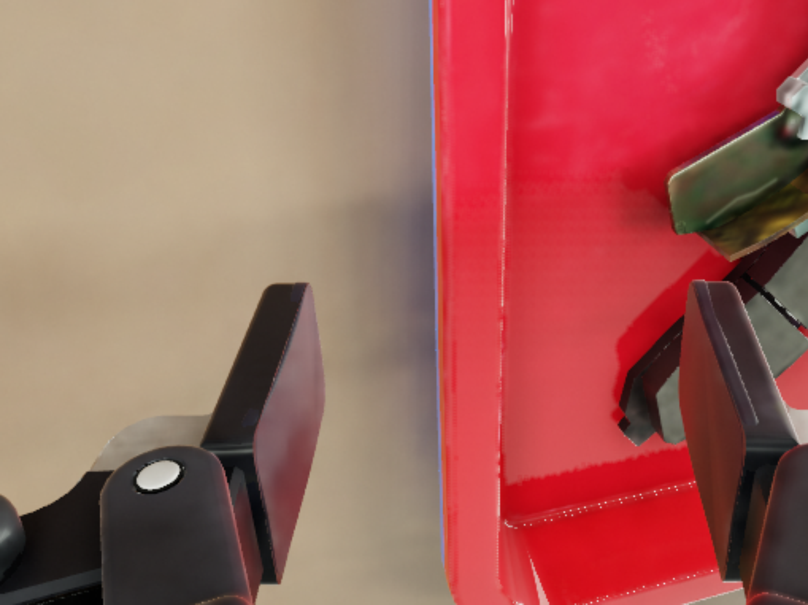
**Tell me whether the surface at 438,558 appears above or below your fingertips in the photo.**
below

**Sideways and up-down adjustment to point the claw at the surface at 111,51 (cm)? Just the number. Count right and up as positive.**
(-8.7, 1.9)

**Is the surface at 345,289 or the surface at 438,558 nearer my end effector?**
surface at 345,289

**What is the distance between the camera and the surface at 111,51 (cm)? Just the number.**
20.0

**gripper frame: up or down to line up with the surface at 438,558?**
down

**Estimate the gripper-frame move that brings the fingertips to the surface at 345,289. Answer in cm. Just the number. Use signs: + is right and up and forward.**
(-4.4, -5.1, 9.8)

